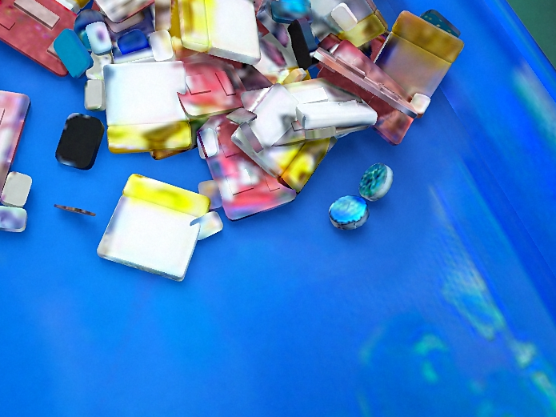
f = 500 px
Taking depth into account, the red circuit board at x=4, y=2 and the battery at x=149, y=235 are 6.6 centimeters apart.
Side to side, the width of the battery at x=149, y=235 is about 1.8 centimeters.
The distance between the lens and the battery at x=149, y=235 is 10.4 centimeters.
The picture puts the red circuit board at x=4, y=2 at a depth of 11.6 centimeters.
